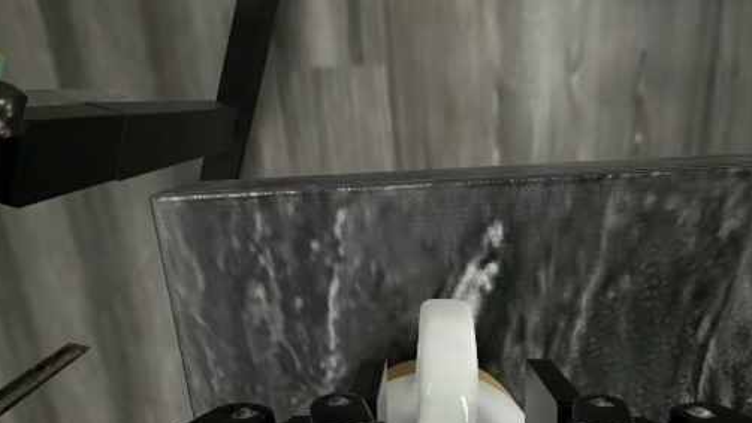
Input: The gripper tips — how far from the spot at pixel (383, 198), in cm? Round it. Digits only.
Output: 9
Input: What's the left-right separation from the fingertips to the spot at pixel (667, 399), in cm? Round it. Digits only. Use signs: + is right.
Output: +10
Input: Compared with the jaws, is the spot at pixel (337, 189) on the left or the right?
Output: left
